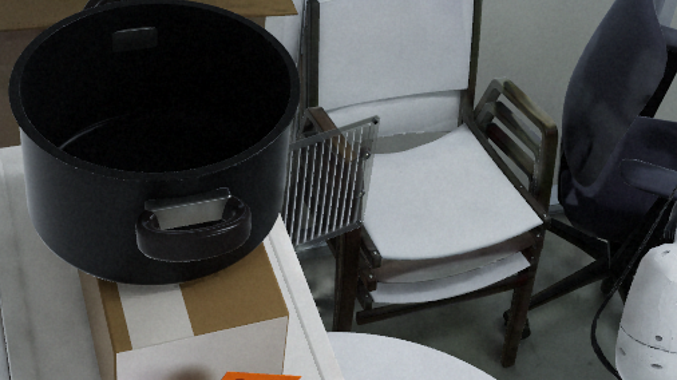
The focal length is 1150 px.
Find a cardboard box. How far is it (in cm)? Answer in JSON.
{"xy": [173, 357], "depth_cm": 96.6}
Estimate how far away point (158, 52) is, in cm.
110.6
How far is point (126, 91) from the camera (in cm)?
112.3
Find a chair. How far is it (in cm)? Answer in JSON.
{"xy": [455, 170], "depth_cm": 287.4}
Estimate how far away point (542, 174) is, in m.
2.706
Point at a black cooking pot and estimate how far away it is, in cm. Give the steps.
Position in the image: (125, 181)
Edges: (13, 114), (287, 159)
Apparent size = √((287 - 13)² + (159 - 114)²) = 278 px
Real size ≈ 22.6 cm
Distance from the camera = focal length · real size / apparent size = 1150 · 22.6 / 278 = 93.5 cm
